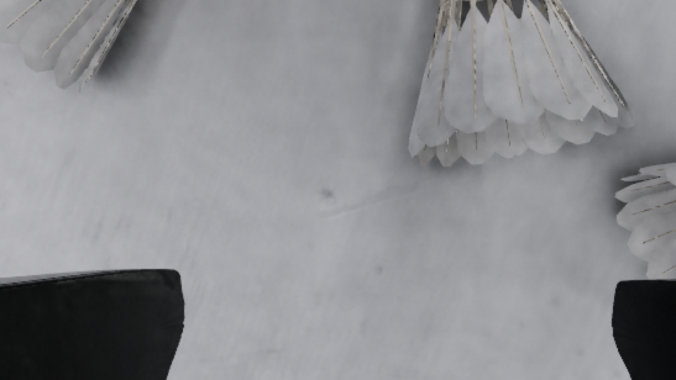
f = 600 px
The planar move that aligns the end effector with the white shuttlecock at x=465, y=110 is 19 mm right and 6 mm up.
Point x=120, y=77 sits 150 mm from the gripper's fingertips.
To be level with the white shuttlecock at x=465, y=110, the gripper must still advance 50 mm.
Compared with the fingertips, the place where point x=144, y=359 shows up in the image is lower.
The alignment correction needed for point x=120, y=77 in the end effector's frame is 97 mm left and 15 mm down.
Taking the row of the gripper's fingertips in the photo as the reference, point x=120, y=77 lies above it.
